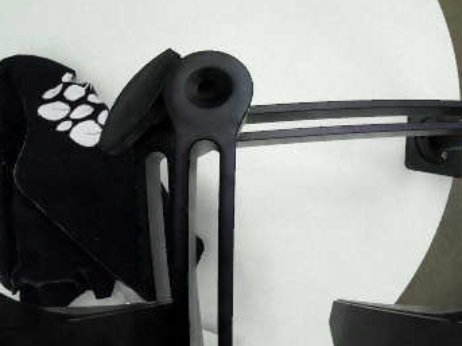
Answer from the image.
**Question:** How far is the point at [326, 6] in front of your fingers, counting only the direction they point (mm)?
**Answer:** Something like 319 millimetres.

**Question:** How far is the point at [148, 288] from where the fingertips are (mm)?
**Answer:** Roughly 41 millimetres.

**Question:** As viewed from the wrist camera, by how much is the point at [326, 6] above or below the gripper's line (mm)?
**Answer:** A correction of 123 millimetres up.

**Question:** Operator check: the point at [326, 6] left or right of TCP?
**Answer:** Easy: right.

